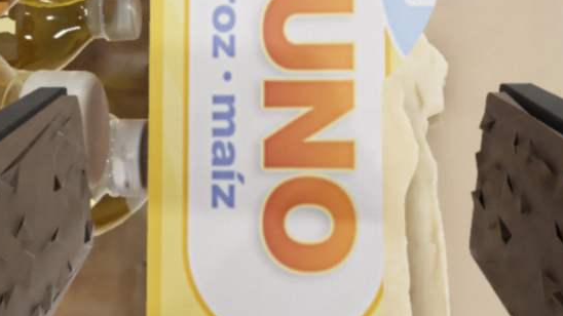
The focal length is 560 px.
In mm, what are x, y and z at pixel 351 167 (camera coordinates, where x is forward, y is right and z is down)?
(95, 11, 1)

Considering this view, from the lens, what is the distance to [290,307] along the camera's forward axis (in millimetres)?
96

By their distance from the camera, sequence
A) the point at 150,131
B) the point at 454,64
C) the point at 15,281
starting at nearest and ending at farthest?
1. the point at 15,281
2. the point at 150,131
3. the point at 454,64

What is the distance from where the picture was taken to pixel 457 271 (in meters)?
0.241

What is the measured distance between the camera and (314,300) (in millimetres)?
96

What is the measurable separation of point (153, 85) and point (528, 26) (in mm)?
194

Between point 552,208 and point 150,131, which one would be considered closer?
point 552,208

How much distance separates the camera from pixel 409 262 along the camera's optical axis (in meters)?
0.191

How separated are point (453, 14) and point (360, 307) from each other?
17.4 cm

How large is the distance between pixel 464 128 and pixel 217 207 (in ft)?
0.553

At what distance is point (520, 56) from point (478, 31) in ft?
0.065

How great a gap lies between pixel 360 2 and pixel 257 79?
22mm

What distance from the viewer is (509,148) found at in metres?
0.072

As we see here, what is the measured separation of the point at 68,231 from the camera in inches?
2.85

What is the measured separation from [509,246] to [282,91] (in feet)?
0.136

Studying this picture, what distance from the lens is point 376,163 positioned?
9.5 cm

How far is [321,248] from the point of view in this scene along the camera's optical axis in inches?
3.77

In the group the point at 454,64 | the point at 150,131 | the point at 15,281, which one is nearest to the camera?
the point at 15,281

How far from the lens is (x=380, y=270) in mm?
96

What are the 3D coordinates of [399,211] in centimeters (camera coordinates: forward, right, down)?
(18.9, 3.7, 1.7)

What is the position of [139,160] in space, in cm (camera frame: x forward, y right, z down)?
(20.7, -5.4, 0.1)
